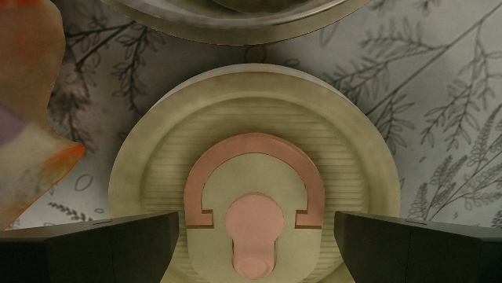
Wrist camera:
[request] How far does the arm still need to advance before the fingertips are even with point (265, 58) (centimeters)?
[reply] Estimated 1.0 cm.
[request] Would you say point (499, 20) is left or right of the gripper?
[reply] The answer is right.
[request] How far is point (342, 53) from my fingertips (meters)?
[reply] Estimated at 0.074 m.
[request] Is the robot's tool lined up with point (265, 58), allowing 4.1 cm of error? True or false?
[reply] false
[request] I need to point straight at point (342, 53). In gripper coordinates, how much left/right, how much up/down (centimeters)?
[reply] It's 3.4 cm right and 6.6 cm up in the gripper's frame.
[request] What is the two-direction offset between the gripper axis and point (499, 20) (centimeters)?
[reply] In the gripper frame, pointing the fingers straight at point (499, 20) calls for a shift of 9.2 cm right and 7.8 cm up.
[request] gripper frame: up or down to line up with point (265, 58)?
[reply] To aim directly at point (265, 58), the end effector must shift, in its own frame, up.
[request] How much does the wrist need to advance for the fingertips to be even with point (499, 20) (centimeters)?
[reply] 0.8 cm along the approach axis.
